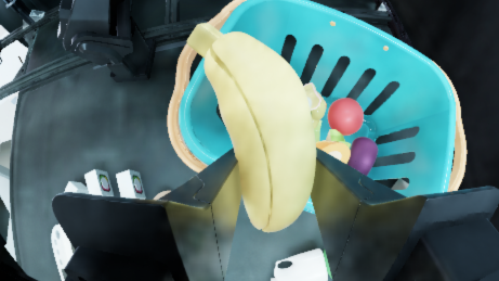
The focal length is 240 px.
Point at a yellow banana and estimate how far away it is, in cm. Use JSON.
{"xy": [260, 87], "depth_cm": 7.1}
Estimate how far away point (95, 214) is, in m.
0.037
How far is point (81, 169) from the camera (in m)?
0.297
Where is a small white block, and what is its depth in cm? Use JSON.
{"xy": [134, 181], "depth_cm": 27.3}
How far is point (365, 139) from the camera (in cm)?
27.3
